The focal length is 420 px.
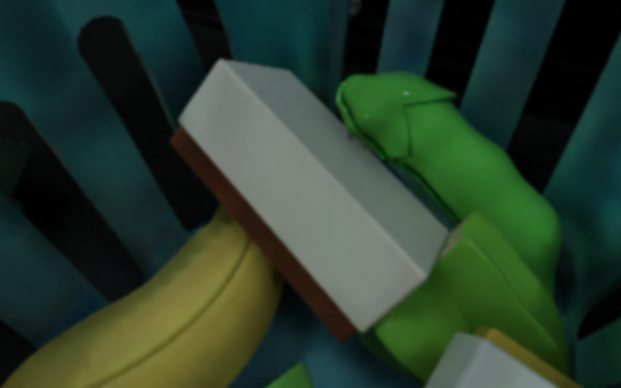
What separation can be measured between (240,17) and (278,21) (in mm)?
14

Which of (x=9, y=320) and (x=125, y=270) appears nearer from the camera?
(x=9, y=320)

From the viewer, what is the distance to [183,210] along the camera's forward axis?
0.172 metres

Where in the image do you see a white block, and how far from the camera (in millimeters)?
(324, 165), 96 millimeters

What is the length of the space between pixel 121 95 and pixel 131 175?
11.6cm

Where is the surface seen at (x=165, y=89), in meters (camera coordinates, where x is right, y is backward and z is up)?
(-0.043, -0.125, 0.032)

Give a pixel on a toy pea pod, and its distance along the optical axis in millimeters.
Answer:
[417, 185], 131 millimeters

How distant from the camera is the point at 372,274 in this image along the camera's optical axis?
0.095m

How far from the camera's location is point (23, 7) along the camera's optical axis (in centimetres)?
8.9

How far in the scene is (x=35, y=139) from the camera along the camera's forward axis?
20.1 centimetres

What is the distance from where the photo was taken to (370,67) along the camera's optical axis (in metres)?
0.228

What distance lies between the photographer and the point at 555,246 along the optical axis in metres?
0.124

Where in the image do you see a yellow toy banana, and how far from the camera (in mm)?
(77, 376), 98 mm

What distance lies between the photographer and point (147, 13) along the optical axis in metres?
0.112

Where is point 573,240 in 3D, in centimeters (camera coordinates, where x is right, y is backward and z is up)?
(8.3, -13.5, -1.4)

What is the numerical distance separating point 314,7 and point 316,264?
9.1 cm

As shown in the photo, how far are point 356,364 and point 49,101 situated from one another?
0.108 m

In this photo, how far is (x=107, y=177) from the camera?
11.9 centimetres

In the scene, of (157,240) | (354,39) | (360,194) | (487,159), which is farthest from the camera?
(354,39)
